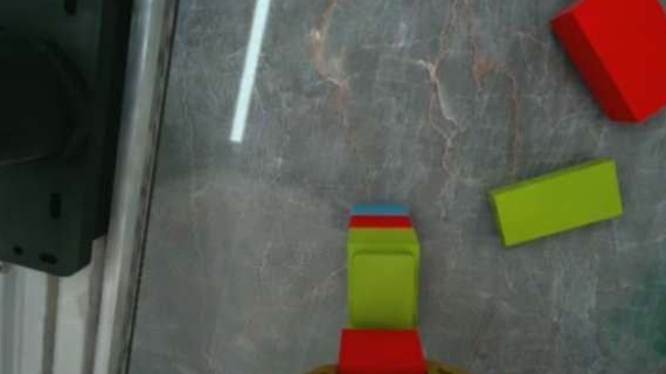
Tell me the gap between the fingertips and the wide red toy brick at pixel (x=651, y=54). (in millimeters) about 183 mm
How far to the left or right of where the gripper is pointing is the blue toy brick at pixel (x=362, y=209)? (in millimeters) left: 6 mm
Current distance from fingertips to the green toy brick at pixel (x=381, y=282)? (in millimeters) about 30 mm
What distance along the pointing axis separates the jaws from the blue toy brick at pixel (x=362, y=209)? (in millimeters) about 65 mm
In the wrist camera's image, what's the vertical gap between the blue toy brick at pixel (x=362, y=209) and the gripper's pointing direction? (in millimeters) up: 42 mm
